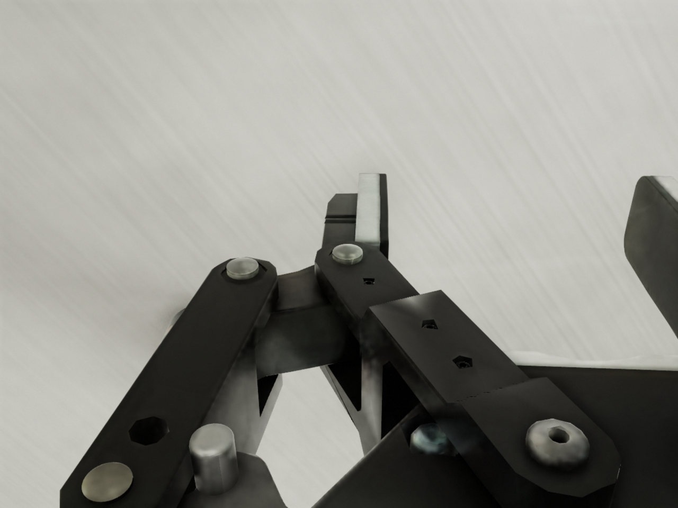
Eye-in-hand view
- Depth to the spot at pixel (28, 82), please. Reply in plain English.
- It's roughly 250 millimeters from the lens.
- What's the camera depth reading for the spot at pixel (162, 87)? Reply in plain English.
- About 247 millimeters from the camera.
- Checking: how far is the spot at pixel (159, 182) from the spot at pixel (516, 106)? Reply in plain English.
- 137 millimeters
- Find the distance between the spot at pixel (162, 87) and the spot at pixel (642, 298). Reply in plain English.
- That's roughly 204 millimeters.
- Which one is farther, camera-wise: the spot at pixel (335, 424) or the spot at pixel (159, 182)? Reply in plain English.
- The spot at pixel (335, 424), it's more distant.
- Which has the larger distance to the camera, the spot at pixel (39, 332) or the spot at pixel (516, 106)? Reply in plain English.
- the spot at pixel (39, 332)
